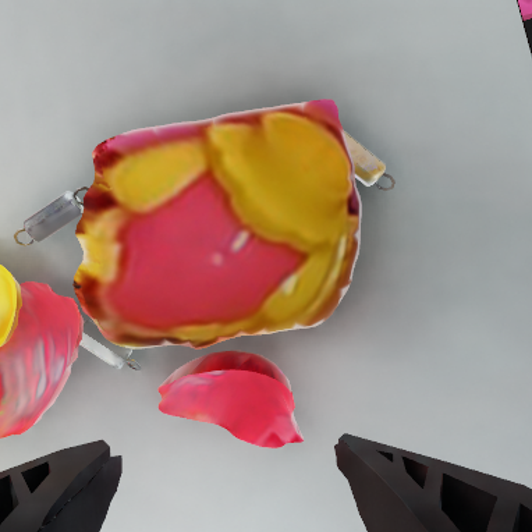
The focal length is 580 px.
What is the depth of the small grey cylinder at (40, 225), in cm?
16.8
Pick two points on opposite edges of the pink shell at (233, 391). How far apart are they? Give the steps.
Real size ~ 3.2 cm
Edge pixels: (175, 371), (293, 412)
Size in pixels = sqrt((293 - 175)**2 + (412 - 371)**2) = 125 px
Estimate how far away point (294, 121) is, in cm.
13.8
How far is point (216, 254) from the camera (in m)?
0.14
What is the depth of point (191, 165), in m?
0.14
